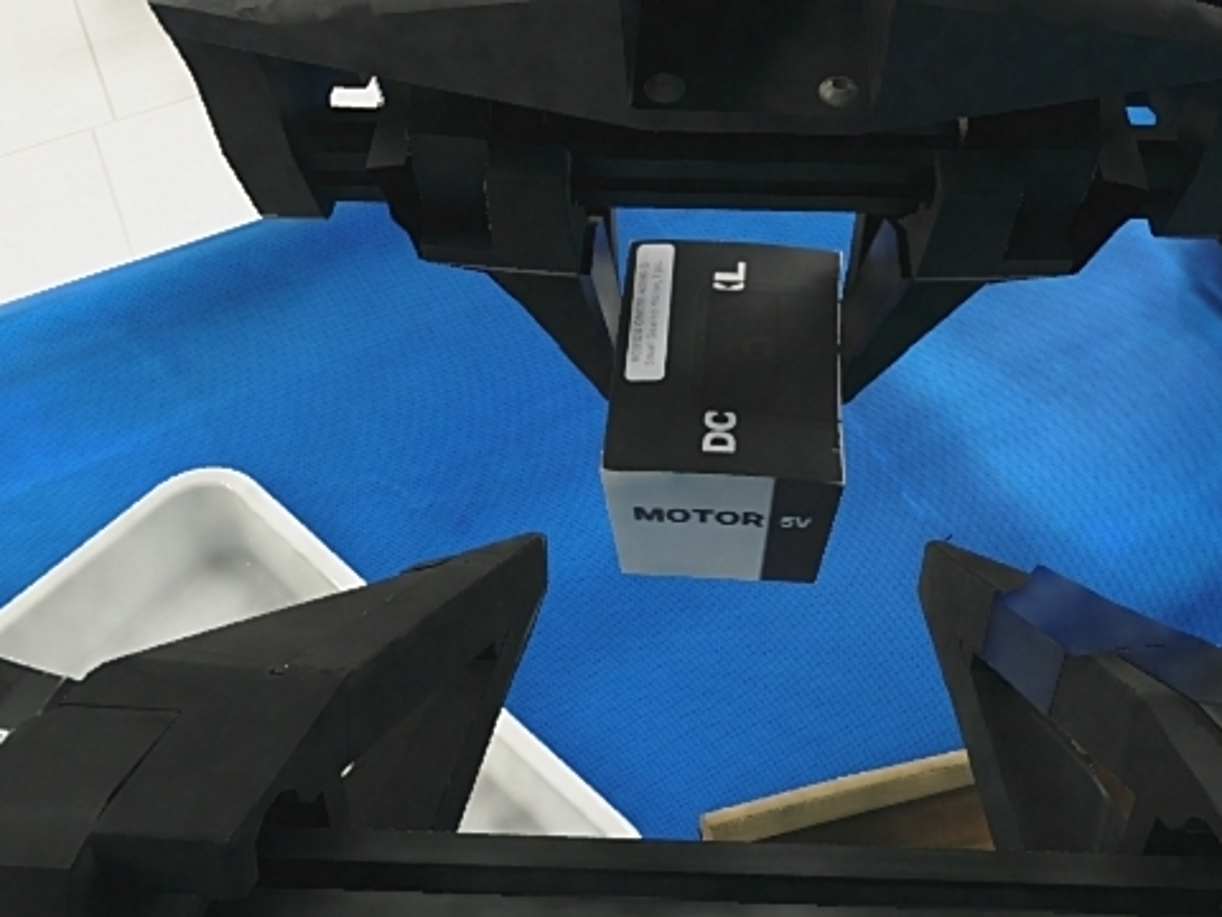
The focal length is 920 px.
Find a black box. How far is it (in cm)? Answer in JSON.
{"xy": [729, 345], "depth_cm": 18.9}
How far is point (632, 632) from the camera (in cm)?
43.8
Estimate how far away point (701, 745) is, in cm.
41.5
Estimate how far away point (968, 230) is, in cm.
13.5
